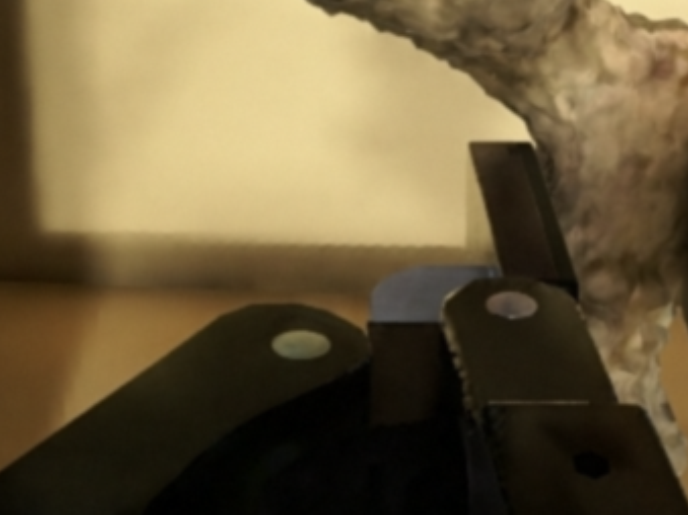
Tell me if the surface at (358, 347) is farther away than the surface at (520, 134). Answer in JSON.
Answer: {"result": false}
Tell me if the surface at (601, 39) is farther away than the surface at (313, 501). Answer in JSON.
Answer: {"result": true}
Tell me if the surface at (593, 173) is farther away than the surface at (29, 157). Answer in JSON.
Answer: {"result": false}
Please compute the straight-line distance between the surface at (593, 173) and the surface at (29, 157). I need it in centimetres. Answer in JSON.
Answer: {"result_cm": 23.3}
